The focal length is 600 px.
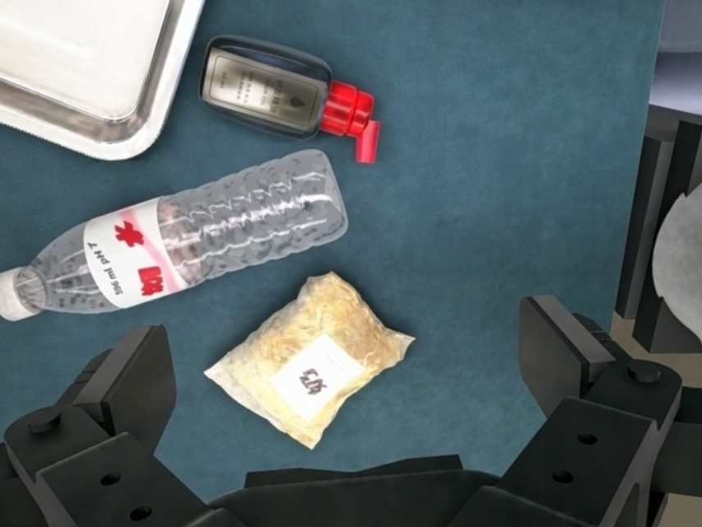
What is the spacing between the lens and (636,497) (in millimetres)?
81

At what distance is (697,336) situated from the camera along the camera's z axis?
1.458ft

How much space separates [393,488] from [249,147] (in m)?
0.35

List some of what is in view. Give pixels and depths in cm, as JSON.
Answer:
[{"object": "beige food bag", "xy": [327, 310], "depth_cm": 41.3}, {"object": "clear water bottle", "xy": [228, 207], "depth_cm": 36.0}, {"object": "small black bottle", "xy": [270, 71], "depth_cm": 35.3}]

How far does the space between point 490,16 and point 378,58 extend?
0.08m

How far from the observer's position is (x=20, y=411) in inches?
18.37

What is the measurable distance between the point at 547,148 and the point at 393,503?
0.38 m

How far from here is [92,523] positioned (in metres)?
0.07

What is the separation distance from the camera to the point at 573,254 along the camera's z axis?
0.44m

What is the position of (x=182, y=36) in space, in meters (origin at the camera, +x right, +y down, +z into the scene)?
(-0.100, -0.134, 0.358)

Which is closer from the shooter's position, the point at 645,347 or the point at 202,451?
the point at 645,347

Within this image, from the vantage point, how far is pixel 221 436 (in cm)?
48.5

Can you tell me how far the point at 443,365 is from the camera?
0.47 metres

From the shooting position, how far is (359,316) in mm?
424

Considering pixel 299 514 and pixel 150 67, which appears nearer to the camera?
pixel 299 514

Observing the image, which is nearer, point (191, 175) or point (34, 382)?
point (191, 175)

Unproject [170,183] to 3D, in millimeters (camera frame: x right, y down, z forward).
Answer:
(-122, -54, 409)

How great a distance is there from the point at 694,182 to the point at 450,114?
0.17m
